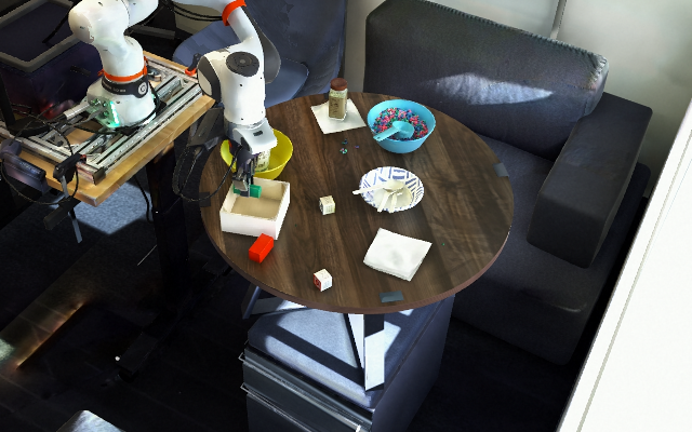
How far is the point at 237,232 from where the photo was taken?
6.124ft

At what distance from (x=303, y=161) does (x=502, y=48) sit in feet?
4.109

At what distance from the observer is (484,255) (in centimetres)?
185.1

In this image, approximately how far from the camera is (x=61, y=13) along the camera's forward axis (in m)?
2.417

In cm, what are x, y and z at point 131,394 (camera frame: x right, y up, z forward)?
(-73.0, -60.9, 275.9)

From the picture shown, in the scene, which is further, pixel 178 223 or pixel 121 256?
pixel 121 256

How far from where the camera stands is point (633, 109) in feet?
9.830

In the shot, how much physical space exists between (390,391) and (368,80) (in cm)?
154.4

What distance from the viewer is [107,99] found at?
7.335ft

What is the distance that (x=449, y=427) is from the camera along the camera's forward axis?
2719mm

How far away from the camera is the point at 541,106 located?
2991mm

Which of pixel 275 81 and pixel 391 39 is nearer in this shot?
pixel 391 39

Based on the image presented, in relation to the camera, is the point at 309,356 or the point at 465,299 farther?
the point at 465,299

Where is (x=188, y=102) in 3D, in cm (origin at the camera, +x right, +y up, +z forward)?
(-47.0, 34.1, 242.0)

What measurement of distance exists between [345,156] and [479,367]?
117.4 cm

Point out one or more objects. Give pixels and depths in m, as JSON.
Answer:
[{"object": "red block", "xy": [258, 245], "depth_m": 1.804}, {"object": "spice bottle", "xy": [341, 99], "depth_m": 2.128}, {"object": "white napkin", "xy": [329, 123], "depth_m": 2.165}, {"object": "blue scoop", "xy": [403, 129], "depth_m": 2.120}, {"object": "blue bowl", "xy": [389, 145], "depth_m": 2.056}, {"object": "patterned bowl", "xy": [412, 197], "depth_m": 1.964}]

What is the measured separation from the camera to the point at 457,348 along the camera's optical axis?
2.952m

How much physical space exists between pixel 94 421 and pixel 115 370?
559mm
